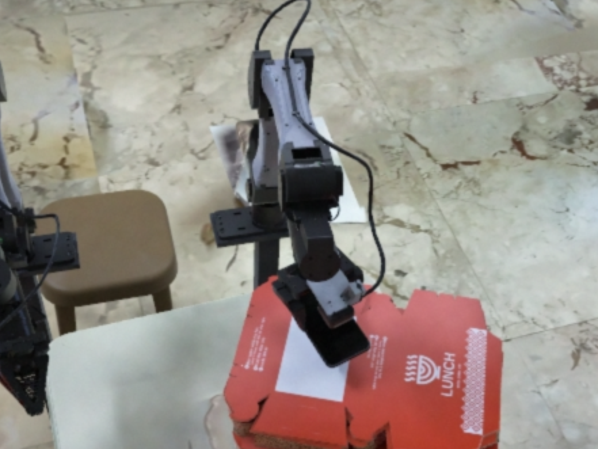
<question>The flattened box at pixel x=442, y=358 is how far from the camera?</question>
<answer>1.4 m</answer>
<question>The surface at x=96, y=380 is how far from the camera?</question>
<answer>1.5 m</answer>
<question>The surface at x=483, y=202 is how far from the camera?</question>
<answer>2.9 m</answer>
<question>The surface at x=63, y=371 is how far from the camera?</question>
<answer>1.5 m</answer>
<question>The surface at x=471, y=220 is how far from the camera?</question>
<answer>2.8 m</answer>
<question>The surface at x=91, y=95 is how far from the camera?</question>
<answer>3.1 m</answer>
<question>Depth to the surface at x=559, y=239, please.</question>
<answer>2.8 m</answer>
